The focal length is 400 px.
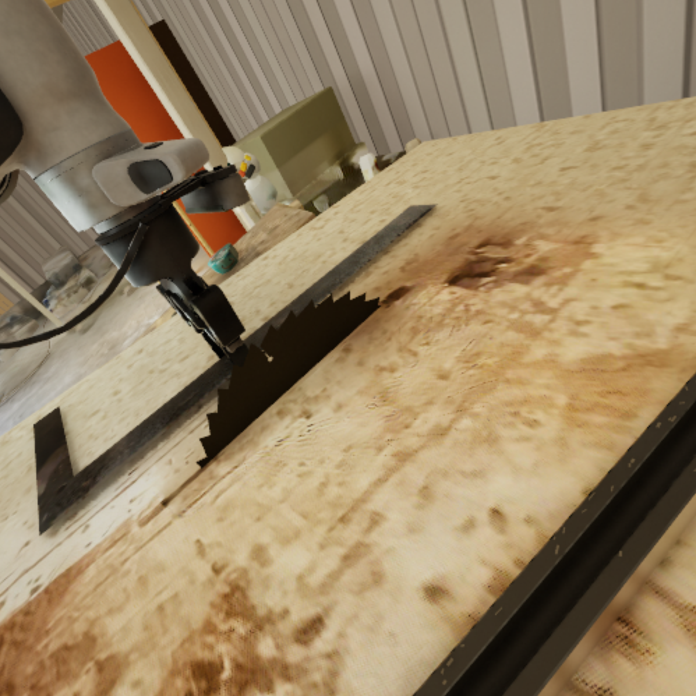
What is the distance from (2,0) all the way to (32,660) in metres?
0.434

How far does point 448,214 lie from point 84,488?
0.527 meters

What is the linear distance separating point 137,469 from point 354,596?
10.52 inches

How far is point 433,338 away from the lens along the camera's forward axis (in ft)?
1.166

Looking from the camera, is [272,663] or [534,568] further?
[272,663]

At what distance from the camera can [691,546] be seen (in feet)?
0.578

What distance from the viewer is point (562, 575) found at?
0.558 feet

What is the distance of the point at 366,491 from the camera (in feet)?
0.857

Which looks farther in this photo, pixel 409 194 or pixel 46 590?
pixel 409 194

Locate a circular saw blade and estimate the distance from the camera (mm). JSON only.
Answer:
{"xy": [318, 324], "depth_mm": 377}

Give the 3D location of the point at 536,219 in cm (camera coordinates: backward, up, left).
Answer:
(-44.0, 13.9, -20.5)

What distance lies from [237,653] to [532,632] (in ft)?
0.511

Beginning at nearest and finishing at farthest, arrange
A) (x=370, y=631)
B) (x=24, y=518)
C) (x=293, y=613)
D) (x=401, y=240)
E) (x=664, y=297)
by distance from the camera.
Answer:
(x=370, y=631) → (x=293, y=613) → (x=664, y=297) → (x=24, y=518) → (x=401, y=240)

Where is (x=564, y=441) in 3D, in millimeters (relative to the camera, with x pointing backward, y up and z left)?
(-236, -55, -127)

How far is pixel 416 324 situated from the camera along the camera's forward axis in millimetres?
381

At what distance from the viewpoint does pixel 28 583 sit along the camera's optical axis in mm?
318

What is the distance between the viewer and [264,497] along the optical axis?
291 millimetres

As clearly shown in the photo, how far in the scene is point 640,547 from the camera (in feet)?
0.519
